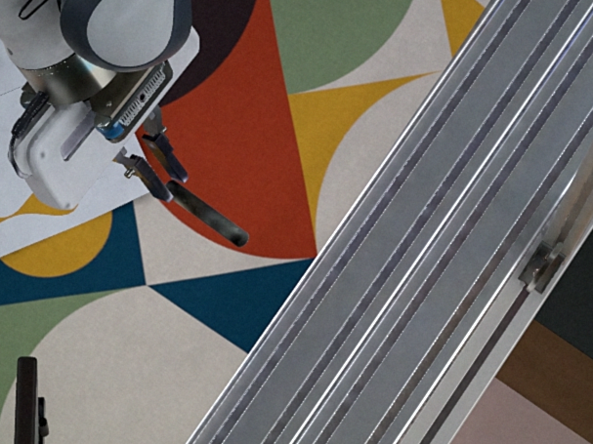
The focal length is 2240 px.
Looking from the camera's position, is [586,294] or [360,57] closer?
[360,57]

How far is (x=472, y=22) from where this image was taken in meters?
2.202

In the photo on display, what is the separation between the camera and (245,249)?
213.3 centimetres

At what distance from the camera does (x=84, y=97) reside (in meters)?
1.855

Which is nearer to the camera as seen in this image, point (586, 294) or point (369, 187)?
point (369, 187)

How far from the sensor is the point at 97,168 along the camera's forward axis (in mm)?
1904

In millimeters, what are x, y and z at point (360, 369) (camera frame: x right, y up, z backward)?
(61, -139, -2110)

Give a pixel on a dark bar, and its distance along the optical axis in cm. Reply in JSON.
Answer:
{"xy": [194, 207], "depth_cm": 198.7}

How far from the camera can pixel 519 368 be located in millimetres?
2878

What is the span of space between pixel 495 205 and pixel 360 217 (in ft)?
0.434

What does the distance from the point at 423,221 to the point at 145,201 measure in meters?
0.269

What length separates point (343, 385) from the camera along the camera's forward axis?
2.105 metres

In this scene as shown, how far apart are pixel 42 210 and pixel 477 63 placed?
45.1 centimetres

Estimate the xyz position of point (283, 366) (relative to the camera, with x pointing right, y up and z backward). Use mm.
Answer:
(-12, -136, -2107)

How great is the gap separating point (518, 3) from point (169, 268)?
17.39 inches

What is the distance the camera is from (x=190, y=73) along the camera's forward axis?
85.61 inches

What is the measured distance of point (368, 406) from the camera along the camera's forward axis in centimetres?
210.2
